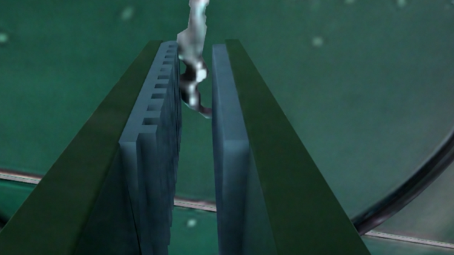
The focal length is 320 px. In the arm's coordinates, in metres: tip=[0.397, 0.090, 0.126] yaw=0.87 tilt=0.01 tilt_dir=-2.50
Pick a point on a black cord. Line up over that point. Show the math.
Black cord: pixel (417, 188)
Spot straight below the gripper: (198, 35)
Error right in the picture ≈ 0.109 m
Error up in the picture ≈ -0.077 m
Picture right, in the arm's axes = (cos(yaw), sin(yaw)) = (cos(0.87), sin(0.87)) = (0.645, 0.764)
Picture up, in the arm's axes = (-sin(yaw), cos(yaw)) = (-0.764, 0.645)
Move = error right × picture right + error up × picture up = 0.109 × (0.645, 0.764) + (-0.077) × (-0.764, 0.645) = (0.129, 0.034) m
Goal = tip + move = (0.397, 0.090) + (0.129, 0.034) = (0.526, 0.124) m
Distance to move = √(0.129² + 0.034²) = 0.133 m
Lined up before the move (within 0.02 m)? 0.133 ≥ 0.02, so no
